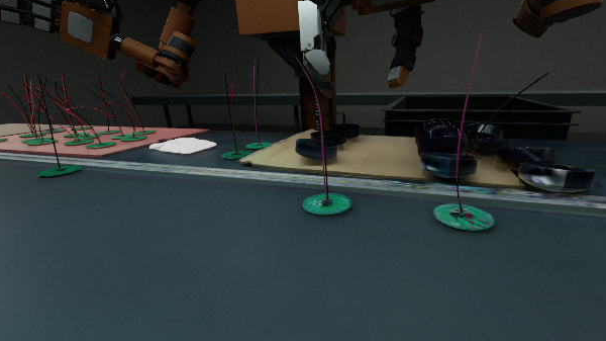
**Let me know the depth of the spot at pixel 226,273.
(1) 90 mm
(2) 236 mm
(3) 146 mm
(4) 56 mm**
2

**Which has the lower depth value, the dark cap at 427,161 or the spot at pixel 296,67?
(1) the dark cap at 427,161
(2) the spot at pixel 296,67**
1

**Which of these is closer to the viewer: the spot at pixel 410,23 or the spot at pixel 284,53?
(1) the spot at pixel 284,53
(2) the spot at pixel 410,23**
2

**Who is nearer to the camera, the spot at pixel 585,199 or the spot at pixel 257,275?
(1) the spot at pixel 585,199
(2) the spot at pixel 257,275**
2

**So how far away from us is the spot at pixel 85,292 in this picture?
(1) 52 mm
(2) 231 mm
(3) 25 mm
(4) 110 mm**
2

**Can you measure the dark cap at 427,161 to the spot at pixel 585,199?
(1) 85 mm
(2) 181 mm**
2

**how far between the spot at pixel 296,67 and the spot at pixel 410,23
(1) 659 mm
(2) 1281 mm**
1

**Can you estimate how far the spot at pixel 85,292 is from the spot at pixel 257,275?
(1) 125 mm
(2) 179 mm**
1

